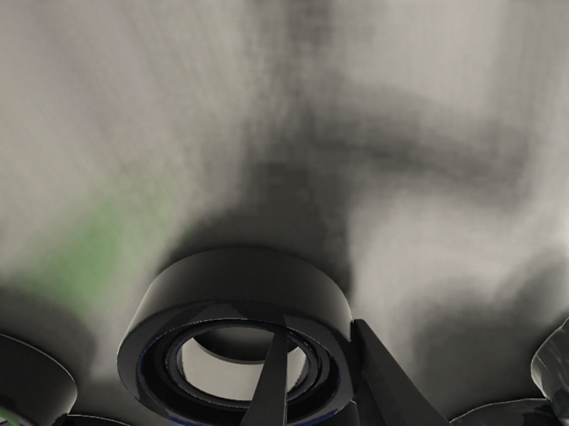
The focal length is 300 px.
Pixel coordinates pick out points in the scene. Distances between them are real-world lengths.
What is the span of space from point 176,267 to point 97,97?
0.156 ft

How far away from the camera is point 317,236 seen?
89 millimetres

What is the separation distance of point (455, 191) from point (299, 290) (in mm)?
50

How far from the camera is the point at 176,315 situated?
7.3cm

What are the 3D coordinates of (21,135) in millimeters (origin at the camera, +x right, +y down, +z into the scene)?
(-63, -19, 72)

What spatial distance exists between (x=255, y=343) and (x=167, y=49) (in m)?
0.103

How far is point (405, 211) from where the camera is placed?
0.084m

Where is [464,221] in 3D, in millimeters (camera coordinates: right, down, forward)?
(52, 2, 86)

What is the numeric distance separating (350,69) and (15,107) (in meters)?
0.076

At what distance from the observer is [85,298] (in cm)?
10.3

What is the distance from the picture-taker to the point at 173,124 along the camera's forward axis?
0.231 ft

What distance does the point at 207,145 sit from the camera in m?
0.073

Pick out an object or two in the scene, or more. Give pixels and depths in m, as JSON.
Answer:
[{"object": "black ring", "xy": [198, 291], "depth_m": 0.074}]

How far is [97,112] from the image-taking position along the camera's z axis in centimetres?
6.9

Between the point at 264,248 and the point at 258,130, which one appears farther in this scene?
the point at 264,248

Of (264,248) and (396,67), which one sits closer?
(396,67)

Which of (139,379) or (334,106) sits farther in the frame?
(139,379)

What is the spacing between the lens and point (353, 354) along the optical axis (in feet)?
0.269
